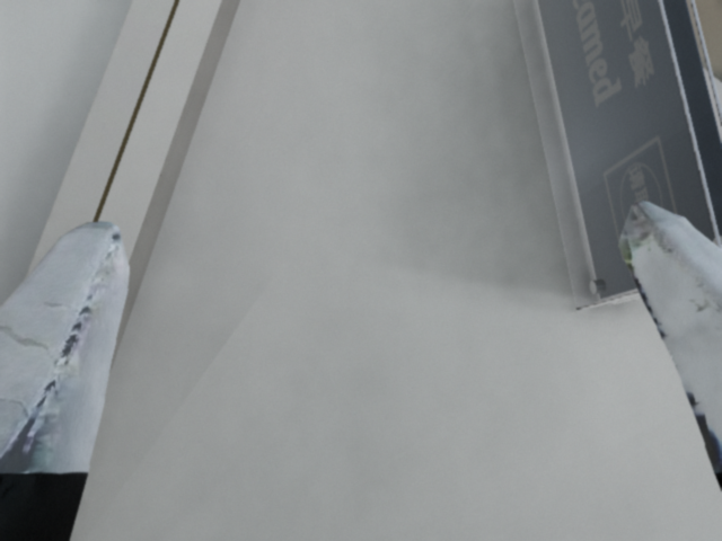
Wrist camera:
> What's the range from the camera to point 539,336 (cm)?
Approximately 29.2cm.
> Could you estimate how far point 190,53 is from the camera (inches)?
It's roughly 10.6in from the lens.
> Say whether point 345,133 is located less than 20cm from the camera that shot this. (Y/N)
N.
